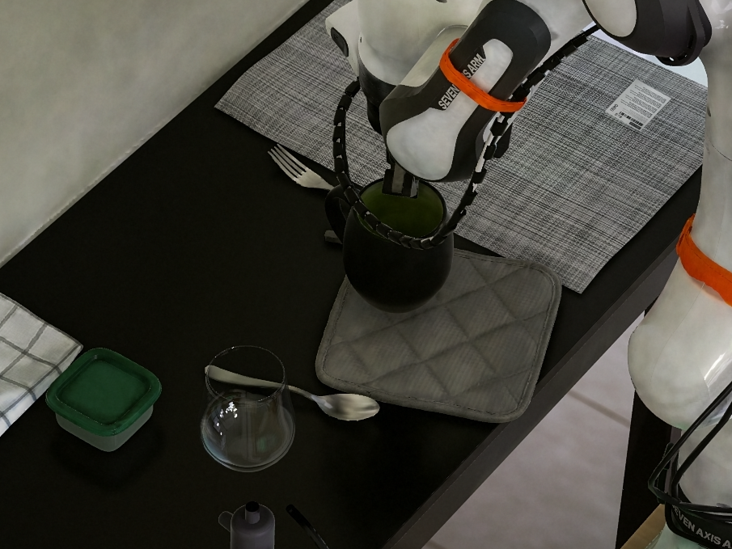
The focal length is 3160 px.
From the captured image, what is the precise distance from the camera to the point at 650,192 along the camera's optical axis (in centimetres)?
315.3

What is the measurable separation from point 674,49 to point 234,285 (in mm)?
835

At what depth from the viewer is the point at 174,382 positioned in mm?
2967

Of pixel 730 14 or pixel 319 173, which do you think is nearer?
pixel 730 14

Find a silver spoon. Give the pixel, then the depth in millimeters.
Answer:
[357,407], 2942 millimeters

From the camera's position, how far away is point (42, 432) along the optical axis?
2920 millimetres

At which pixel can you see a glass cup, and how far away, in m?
[260, 415], 2.816 m

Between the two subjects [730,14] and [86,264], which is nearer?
[730,14]

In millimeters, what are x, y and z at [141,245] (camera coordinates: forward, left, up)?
(3093, 219, 29)

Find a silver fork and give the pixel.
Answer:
[304, 181]

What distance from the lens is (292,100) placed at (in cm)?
323.6

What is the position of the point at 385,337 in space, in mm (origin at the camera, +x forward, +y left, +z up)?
(2998, -18, -60)

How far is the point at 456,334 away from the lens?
3.002m

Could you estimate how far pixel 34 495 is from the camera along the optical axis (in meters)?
2.867

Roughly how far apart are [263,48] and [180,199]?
24.0cm

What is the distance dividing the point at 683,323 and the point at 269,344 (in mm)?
659

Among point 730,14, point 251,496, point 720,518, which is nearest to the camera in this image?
point 730,14

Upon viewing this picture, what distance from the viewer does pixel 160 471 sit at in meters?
2.889

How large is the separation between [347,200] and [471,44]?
1.512 ft

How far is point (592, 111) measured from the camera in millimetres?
3236
